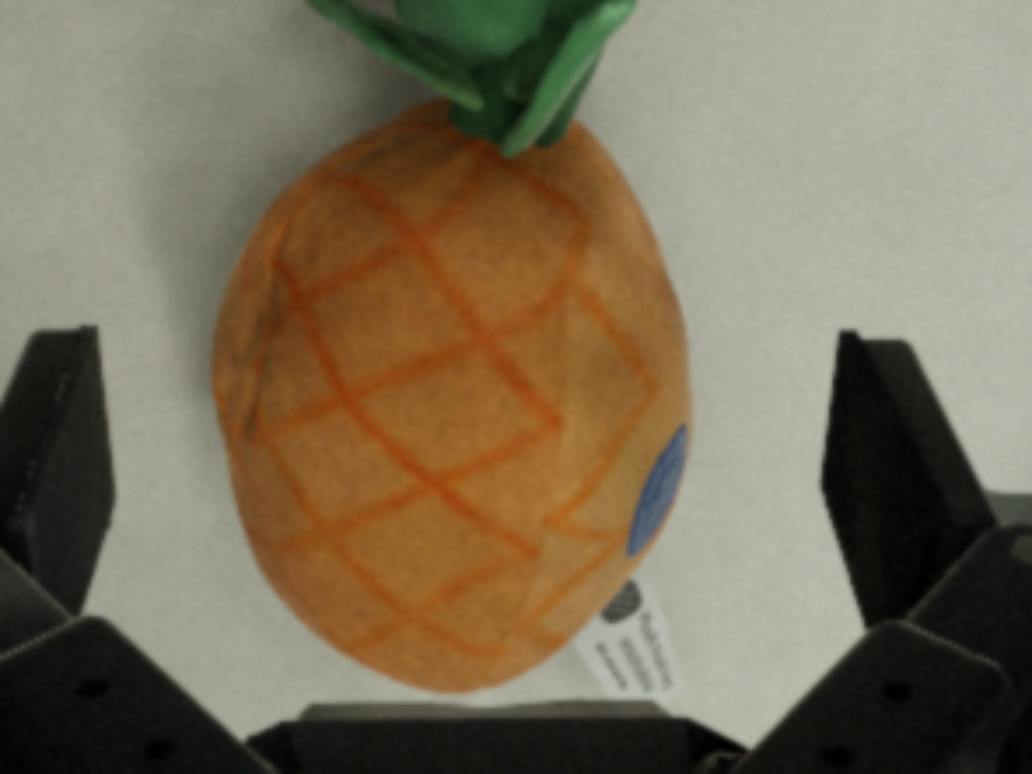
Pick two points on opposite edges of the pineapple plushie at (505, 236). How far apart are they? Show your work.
Physical size ≈ 6.7 cm
Endpoints: (248, 236), (653, 236)
Size in the image = 653 − 248 = 405 px
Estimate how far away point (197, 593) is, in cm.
36.5
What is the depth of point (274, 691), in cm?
37.7
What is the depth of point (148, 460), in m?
0.350
